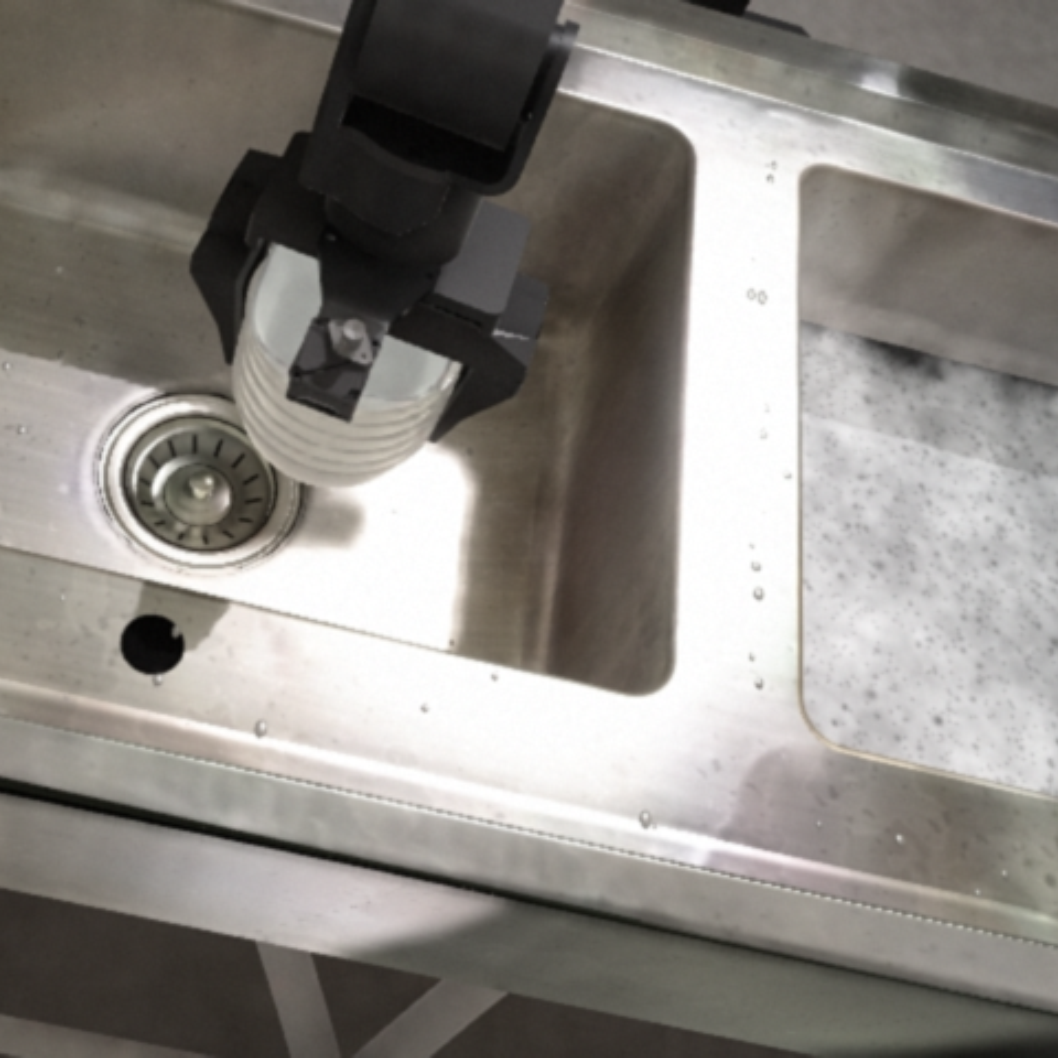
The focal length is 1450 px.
To grasp the silver sink strainer plug, the gripper must open about 7.8 centimeters.
The range from the camera to the silver sink strainer plug is 79.9 centimeters.
